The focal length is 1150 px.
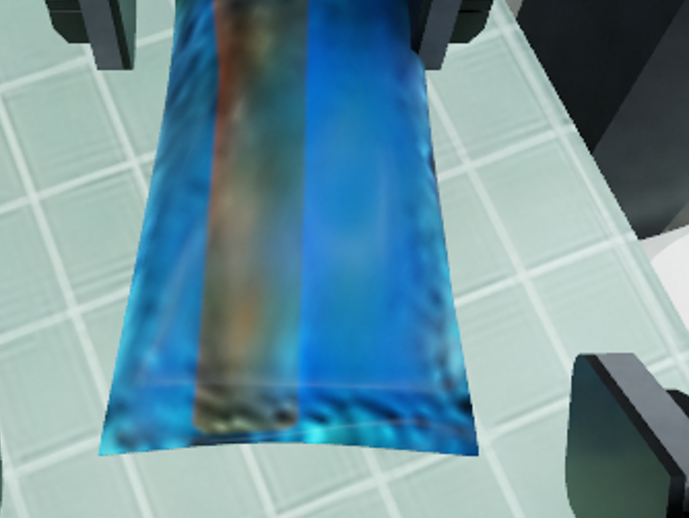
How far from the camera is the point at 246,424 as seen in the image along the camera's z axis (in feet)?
0.616

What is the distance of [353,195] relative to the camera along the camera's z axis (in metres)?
0.196

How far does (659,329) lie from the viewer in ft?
1.384

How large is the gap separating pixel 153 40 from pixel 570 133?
165 mm

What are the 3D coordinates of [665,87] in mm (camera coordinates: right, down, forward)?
(210, -112, 776)

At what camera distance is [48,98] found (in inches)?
17.28

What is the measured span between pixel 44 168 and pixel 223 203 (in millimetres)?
253

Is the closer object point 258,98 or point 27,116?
point 258,98

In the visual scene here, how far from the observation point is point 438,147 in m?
0.442

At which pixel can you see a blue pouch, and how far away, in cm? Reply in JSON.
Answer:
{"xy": [316, 209], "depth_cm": 19.5}

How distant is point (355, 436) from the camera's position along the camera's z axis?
189 millimetres

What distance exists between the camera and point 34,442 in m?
0.391

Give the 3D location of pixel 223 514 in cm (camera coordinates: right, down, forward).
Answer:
(-4.1, 8.7, 38.7)

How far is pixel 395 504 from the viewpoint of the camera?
1.288 feet

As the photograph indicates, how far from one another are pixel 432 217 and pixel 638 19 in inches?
22.33

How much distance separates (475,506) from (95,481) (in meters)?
0.130

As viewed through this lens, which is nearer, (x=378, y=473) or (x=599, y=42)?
(x=378, y=473)

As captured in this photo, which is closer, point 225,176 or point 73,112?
point 225,176
